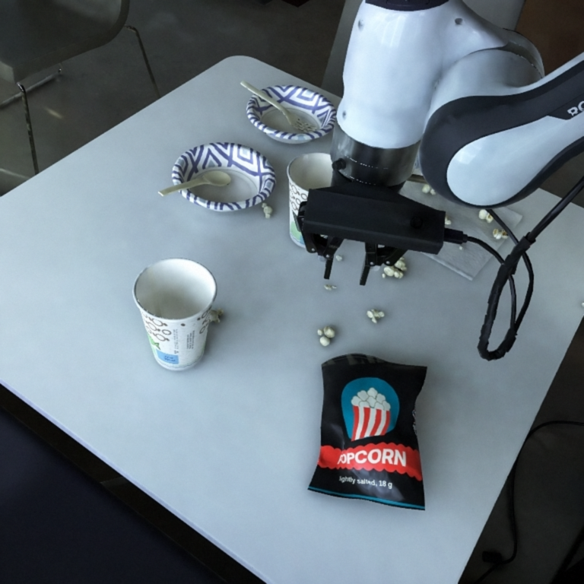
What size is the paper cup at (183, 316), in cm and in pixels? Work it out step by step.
Actual size ~ 12.6 cm
Endpoints: (163, 259), (199, 359)
Size in pixels = sqrt((199 - 163)**2 + (359 - 259)**2) = 106 px
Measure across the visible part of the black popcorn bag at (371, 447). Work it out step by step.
Actual size ~ 16.3 cm
Endpoints: (366, 500), (381, 359)
Size in pixels = sqrt((381 - 366)**2 + (500 - 359)**2) = 142 px
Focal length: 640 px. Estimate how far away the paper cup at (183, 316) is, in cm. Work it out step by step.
Distance = focal length * actual size / size in pixels = 640 * 12.6 / 106 = 76.1 cm
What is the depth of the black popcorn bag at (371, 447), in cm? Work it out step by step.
Distance = focal length * actual size / size in pixels = 640 * 16.3 / 142 = 73.5 cm
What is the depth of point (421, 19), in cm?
50.6
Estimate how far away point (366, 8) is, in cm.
52.6
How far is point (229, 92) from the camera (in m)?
1.139
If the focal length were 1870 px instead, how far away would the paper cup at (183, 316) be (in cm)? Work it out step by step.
Distance = focal length * actual size / size in pixels = 1870 * 12.6 / 106 = 222.3 cm
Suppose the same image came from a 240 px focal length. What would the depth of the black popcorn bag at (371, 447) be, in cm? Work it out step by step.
Distance = focal length * actual size / size in pixels = 240 * 16.3 / 142 = 27.5 cm
